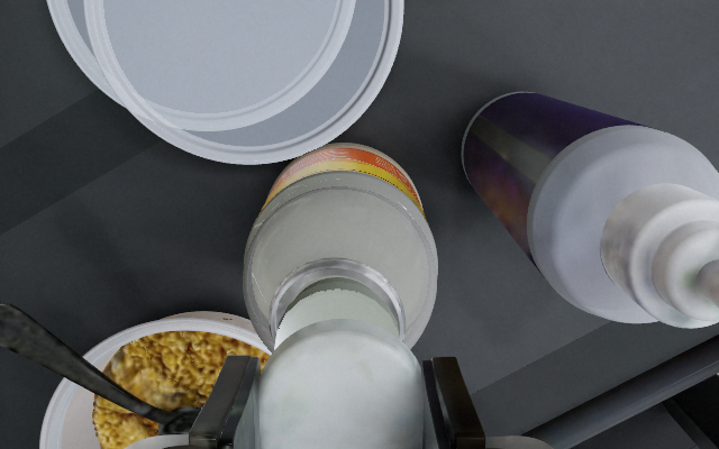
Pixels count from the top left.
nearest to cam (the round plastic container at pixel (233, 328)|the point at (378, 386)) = The point at (378, 386).
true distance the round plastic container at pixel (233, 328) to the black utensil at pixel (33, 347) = 7.0 centimetres.
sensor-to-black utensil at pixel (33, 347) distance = 28.6 centimetres.
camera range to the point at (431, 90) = 32.3 centimetres.
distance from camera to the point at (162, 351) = 33.8 centimetres.
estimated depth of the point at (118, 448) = 35.1 centimetres.
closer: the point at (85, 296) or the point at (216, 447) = The point at (216, 447).
